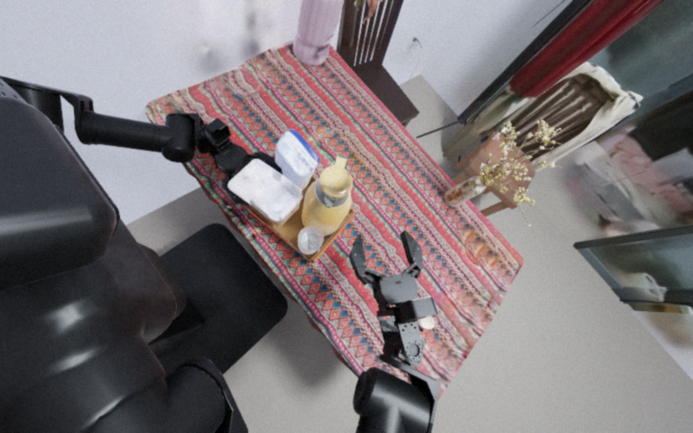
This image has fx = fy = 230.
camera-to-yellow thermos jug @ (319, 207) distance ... 58.4 cm
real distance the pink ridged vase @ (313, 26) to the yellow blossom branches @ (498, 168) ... 81.5 cm
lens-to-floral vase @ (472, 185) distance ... 81.2 cm
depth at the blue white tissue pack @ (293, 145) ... 60.1 cm
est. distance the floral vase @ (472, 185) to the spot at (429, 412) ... 68.2 cm
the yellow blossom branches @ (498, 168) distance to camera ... 75.2 cm
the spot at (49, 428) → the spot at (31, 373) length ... 4.5 cm
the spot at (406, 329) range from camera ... 41.5 cm
